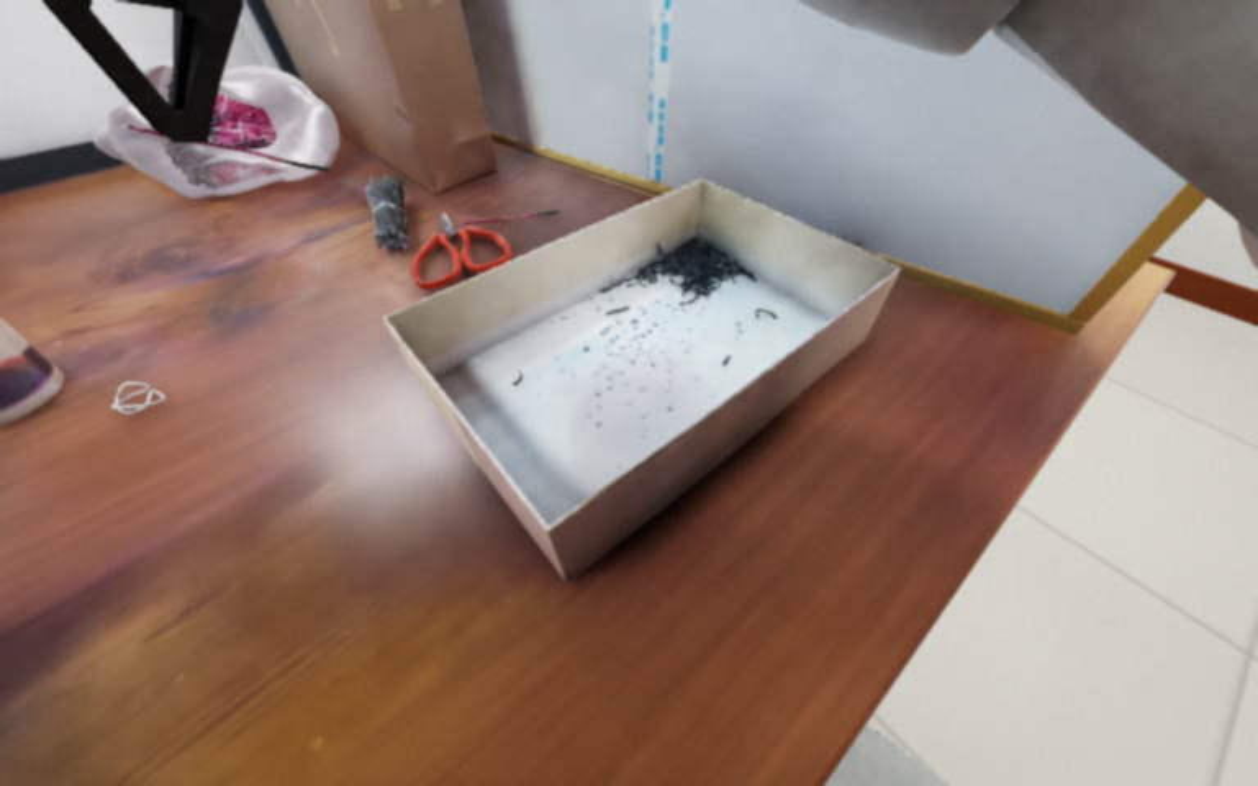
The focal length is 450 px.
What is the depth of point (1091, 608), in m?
0.88
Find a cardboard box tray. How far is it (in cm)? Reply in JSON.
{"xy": [580, 408], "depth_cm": 26.4}
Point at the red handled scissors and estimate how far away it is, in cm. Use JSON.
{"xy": [452, 249], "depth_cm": 36.8}
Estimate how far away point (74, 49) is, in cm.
46.6
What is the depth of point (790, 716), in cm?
16.9
